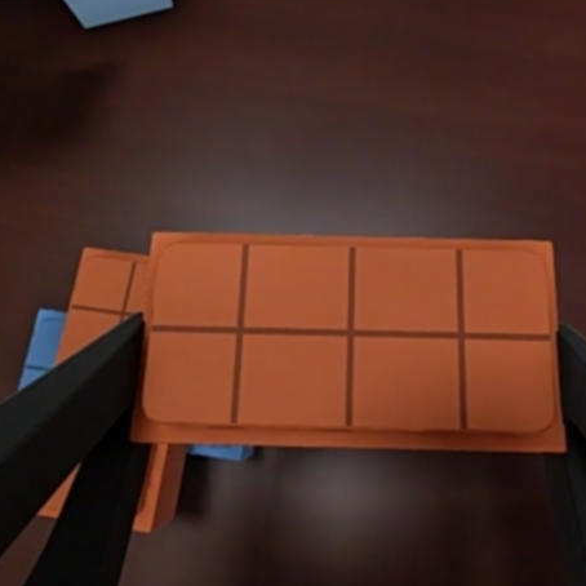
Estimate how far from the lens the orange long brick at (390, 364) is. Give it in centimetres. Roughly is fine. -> Maybe 9 cm.
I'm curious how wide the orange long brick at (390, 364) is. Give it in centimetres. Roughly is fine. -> Just about 3 cm.
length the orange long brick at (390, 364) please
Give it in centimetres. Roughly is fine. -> 6 cm, roughly.
